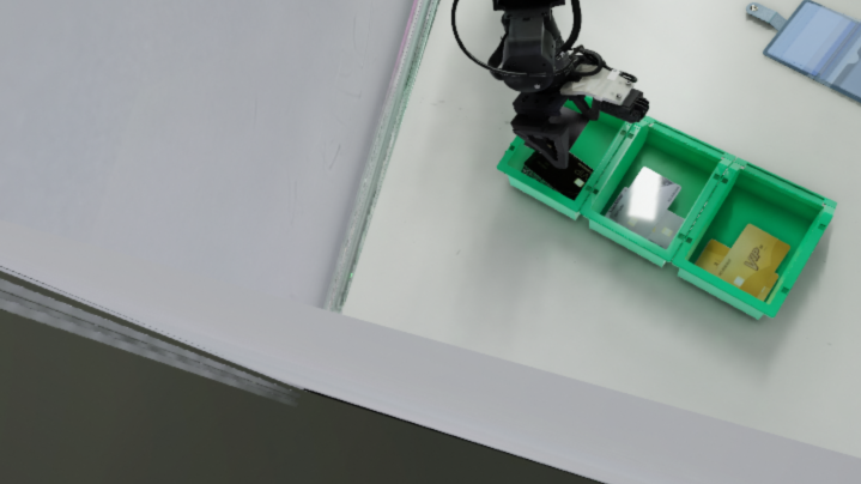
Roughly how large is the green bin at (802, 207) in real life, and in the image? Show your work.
Real size: about 17.2 cm
Edge pixels: (718, 297), (786, 179)
Apparent size = sqrt((786 - 718)^2 + (297 - 179)^2) = 136 px
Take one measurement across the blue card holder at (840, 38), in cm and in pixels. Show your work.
Real size: about 10.2 cm
Edge pixels: (810, 78), (843, 13)
Apparent size = sqrt((843 - 810)^2 + (78 - 13)^2) = 73 px
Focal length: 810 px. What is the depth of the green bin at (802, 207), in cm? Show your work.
Depth = focal length * real size / apparent size = 810 * 17.2 / 136 = 102.4 cm
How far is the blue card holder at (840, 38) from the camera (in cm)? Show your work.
Depth = focal length * real size / apparent size = 810 * 10.2 / 73 = 113.2 cm
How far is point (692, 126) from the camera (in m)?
1.11
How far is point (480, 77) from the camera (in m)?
1.24
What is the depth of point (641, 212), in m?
1.06
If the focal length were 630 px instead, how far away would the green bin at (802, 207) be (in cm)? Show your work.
Depth = focal length * real size / apparent size = 630 * 17.2 / 136 = 79.7 cm
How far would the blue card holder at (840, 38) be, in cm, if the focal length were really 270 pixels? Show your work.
Depth = focal length * real size / apparent size = 270 * 10.2 / 73 = 37.7 cm
